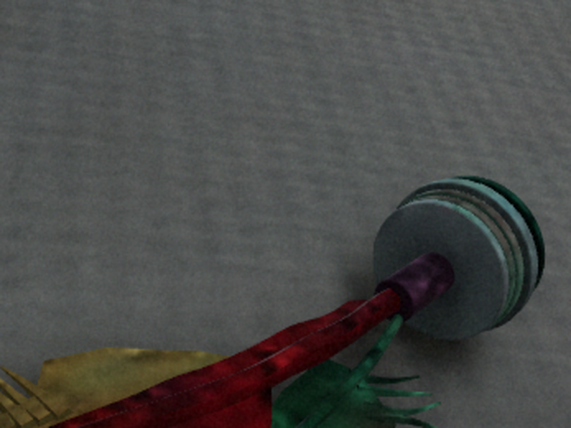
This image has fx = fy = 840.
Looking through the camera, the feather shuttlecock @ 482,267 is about 18.3 centimetres away.
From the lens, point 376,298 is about 17.2 centimetres away.
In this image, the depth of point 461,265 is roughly 18.6 centimetres.
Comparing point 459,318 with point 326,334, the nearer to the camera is point 326,334.
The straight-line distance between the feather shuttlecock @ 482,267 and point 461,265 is 0.5 centimetres.
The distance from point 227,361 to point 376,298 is 3.8 centimetres.
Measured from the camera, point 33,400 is 15.5 centimetres away.
